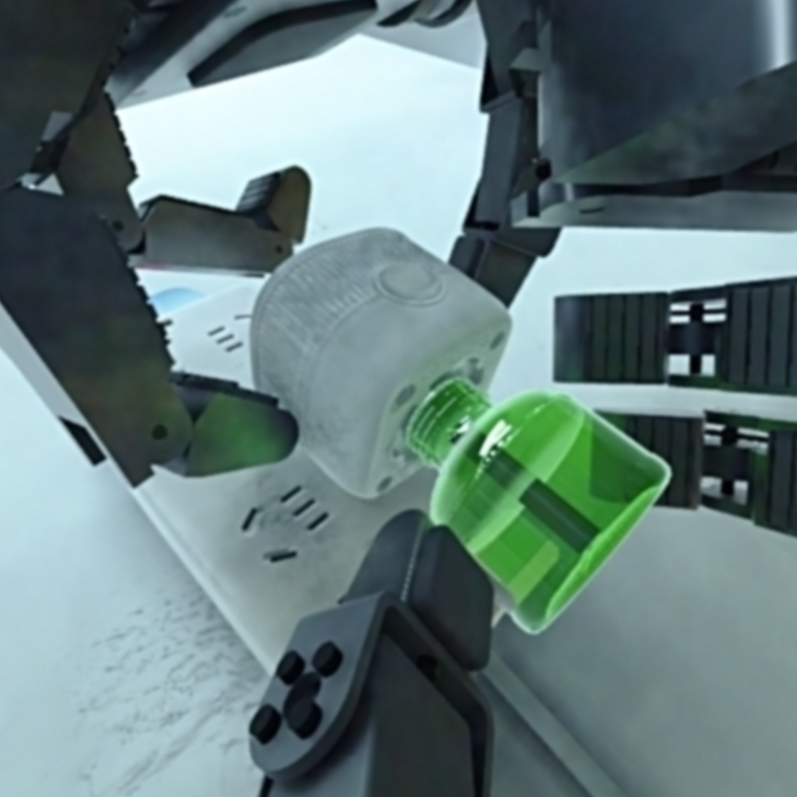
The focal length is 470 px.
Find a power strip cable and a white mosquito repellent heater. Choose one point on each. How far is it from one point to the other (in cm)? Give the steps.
Power strip cable: pixel (594, 782), depth ≈ 11.8 cm
White mosquito repellent heater: pixel (401, 313), depth ≈ 10.0 cm
Gap across the image ≈ 12.5 cm
Depth gap = 11.8 - 10.0 = 1.8 cm
Straight-line distance = √(gap across the image² + depth gap²) = √(12.5² + 1.8²) = 12.6 cm
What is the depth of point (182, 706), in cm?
13.5
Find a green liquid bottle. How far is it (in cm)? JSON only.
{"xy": [525, 462], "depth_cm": 8.7}
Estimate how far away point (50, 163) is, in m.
0.10
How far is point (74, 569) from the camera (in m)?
0.16
